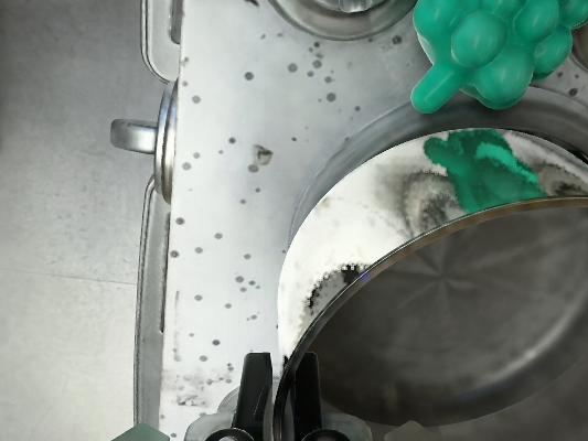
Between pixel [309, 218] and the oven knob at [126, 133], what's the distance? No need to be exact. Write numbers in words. ten centimetres
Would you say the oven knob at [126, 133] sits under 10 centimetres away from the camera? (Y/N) N
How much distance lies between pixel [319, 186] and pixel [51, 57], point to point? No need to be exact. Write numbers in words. sixty-five centimetres
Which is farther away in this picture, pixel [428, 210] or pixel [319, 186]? pixel [319, 186]
